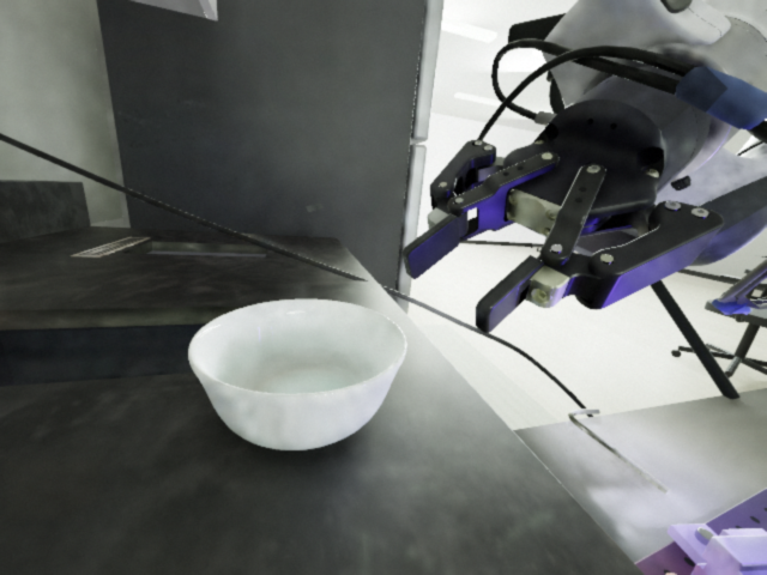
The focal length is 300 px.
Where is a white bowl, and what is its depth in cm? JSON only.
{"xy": [263, 387], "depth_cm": 19.8}
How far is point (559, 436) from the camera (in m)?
0.355
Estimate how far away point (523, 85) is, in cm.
18.7
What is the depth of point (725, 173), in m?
0.244
